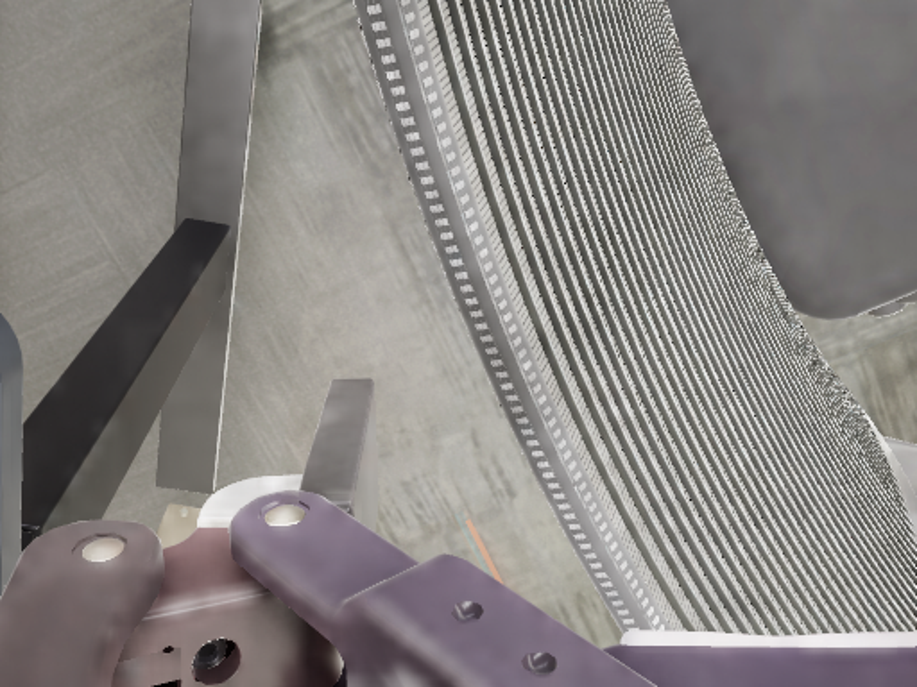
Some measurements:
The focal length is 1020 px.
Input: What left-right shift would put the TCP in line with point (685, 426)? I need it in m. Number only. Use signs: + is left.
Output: -0.037
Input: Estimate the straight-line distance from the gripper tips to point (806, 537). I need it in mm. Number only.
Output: 221
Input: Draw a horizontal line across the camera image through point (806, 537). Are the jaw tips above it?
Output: yes
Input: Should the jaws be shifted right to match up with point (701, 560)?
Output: yes
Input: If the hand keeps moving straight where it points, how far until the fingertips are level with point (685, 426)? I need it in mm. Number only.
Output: 117
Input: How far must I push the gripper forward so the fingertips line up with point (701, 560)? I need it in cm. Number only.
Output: 9.0
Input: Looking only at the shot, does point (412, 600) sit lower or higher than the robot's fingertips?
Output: lower
